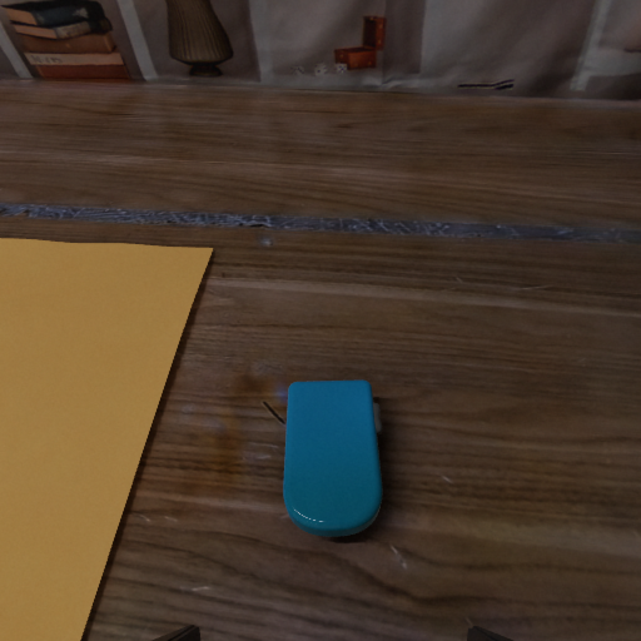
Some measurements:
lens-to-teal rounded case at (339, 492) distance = 10.4 inches
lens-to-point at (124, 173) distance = 20.4 inches
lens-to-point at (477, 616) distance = 9.9 inches
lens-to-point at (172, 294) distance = 15.7 inches
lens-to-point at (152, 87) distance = 25.4 inches
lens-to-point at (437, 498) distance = 11.5 inches
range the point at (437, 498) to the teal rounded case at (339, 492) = 2.6 inches
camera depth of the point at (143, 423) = 12.7 inches
